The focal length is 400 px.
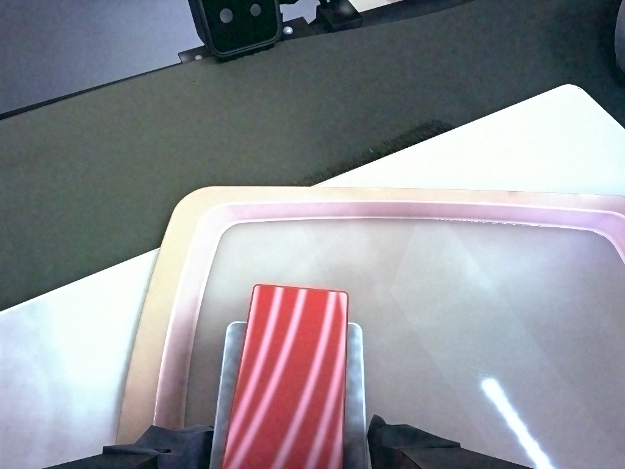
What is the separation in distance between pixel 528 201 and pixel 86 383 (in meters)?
0.197

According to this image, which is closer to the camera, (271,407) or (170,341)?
(271,407)

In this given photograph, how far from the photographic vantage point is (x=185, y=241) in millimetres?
165

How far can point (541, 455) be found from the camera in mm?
140

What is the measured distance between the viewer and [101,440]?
14.2 centimetres

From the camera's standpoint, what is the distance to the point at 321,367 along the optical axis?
89 mm

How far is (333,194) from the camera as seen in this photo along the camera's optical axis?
0.176 m

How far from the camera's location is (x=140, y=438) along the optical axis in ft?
0.267

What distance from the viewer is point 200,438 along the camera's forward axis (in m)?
0.092

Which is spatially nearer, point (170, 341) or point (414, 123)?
point (170, 341)

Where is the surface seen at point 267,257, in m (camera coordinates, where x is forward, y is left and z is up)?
(0.171, 0.020, -0.010)

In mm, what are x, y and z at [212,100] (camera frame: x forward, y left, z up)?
(224, 56, 75)

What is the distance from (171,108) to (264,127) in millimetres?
54

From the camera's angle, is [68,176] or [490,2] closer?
[68,176]

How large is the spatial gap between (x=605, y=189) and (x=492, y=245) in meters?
0.073

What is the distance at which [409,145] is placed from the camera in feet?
0.702

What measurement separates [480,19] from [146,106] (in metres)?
0.219
